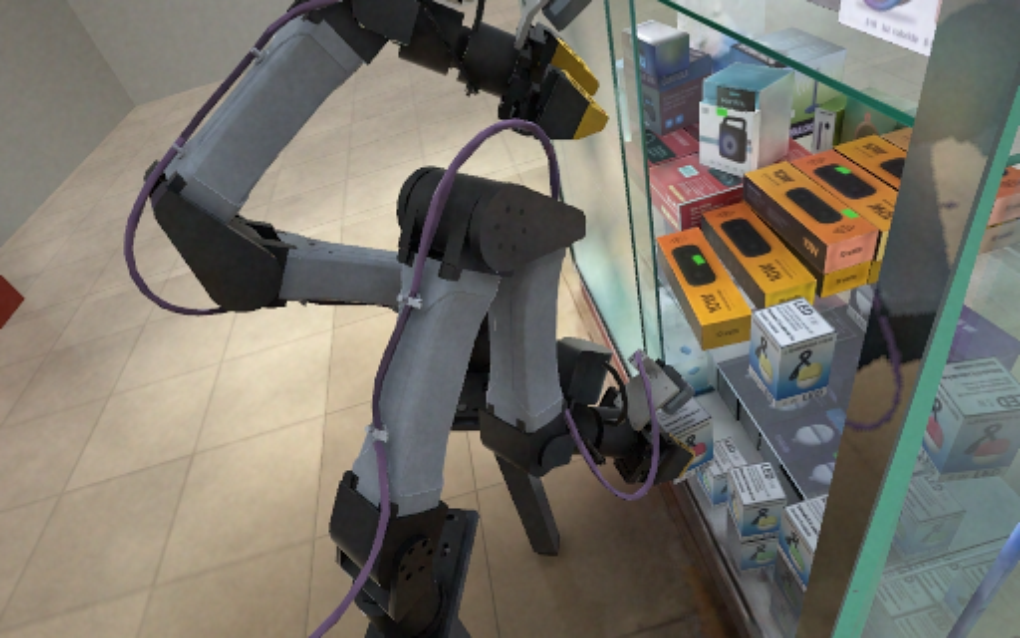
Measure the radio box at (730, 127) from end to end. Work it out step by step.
Physical size ~ 12.8 cm
Opposite edges: (730, 87), (730, 173)
Size in pixels = 173 - 87 = 86 px
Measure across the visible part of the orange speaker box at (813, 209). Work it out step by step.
Physical size ~ 7.8 cm
Opposite edges: (787, 239), (828, 193)
Size in pixels = sqrt((828 - 787)**2 + (239 - 193)**2) = 62 px
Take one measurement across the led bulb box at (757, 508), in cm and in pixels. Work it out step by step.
Physical size ~ 10.7 cm
Opposite edges: (750, 464), (763, 537)
Size in pixels = sqrt((763 - 750)**2 + (537 - 464)**2) = 74 px
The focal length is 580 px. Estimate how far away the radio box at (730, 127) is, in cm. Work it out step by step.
Distance from the camera = focal length * physical size / size in pixels = 580 * 12.8 / 86 = 86.3 cm
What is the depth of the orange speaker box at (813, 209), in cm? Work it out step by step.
Distance from the camera = focal length * physical size / size in pixels = 580 * 7.8 / 62 = 73.0 cm
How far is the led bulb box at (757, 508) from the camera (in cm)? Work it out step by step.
Distance from the camera = focal length * physical size / size in pixels = 580 * 10.7 / 74 = 83.9 cm
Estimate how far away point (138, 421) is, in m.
1.642
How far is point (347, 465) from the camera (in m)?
1.347
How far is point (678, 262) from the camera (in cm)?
78.9
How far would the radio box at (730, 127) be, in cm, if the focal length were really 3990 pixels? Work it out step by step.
Distance from the camera = focal length * physical size / size in pixels = 3990 * 12.8 / 86 = 593.9 cm
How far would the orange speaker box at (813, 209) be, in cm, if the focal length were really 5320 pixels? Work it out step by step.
Distance from the camera = focal length * physical size / size in pixels = 5320 * 7.8 / 62 = 669.3 cm
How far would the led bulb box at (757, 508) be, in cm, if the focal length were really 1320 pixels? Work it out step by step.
Distance from the camera = focal length * physical size / size in pixels = 1320 * 10.7 / 74 = 190.9 cm
